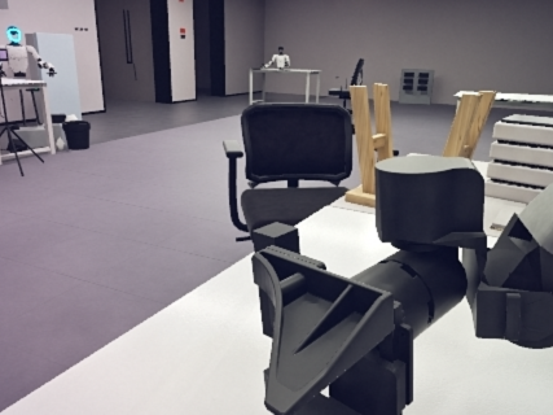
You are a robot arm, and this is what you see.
Q: Compute the depth of the point at 169,341 in camera coordinates.
A. 13 inches B. 21 inches
A: B. 21 inches
Q: Compute the depth of the wooden stool at pixel 359,101 in camera coordinates.
A. 39 inches B. 20 inches
A: A. 39 inches
Q: Compute the depth of the point at 457,414 in camera coordinates.
A. 32 inches B. 17 inches
A: B. 17 inches
Q: Compute the depth of the point at 205,345 in camera coordinates.
A. 21 inches B. 12 inches
A: A. 21 inches
Q: Compute the depth of the point at 494,306 in camera coordinates.
A. 18 inches B. 8 inches C. 12 inches
A: C. 12 inches
Q: Compute the depth of the point at 284,118 in camera coordinates.
A. 362 inches B. 131 inches C. 79 inches D. 218 inches
A: C. 79 inches
Q: Determine the distance from the wooden stool at pixel 359,101 to the point at 457,414.
A. 10 inches B. 45 inches C. 27 inches D. 17 inches
A: C. 27 inches
